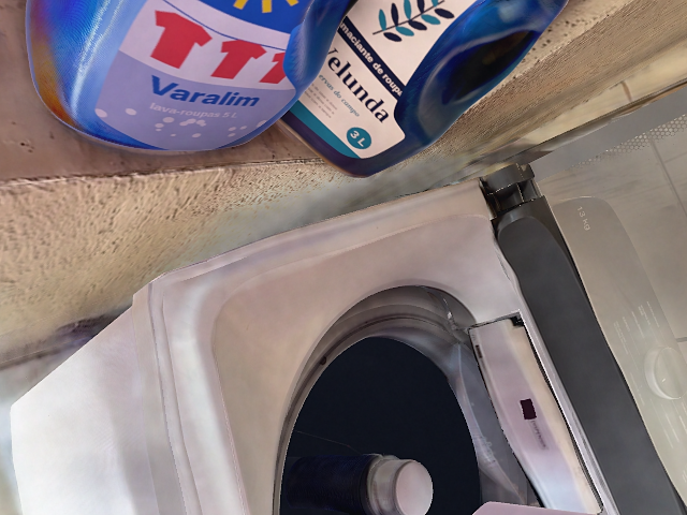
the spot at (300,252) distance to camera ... 370 mm.
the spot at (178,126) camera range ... 353 mm.
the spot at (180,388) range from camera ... 311 mm.
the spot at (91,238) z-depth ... 459 mm.
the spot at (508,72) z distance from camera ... 405 mm.
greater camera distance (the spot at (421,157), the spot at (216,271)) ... The spot at (421,157).
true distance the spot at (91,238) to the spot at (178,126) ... 176 mm.
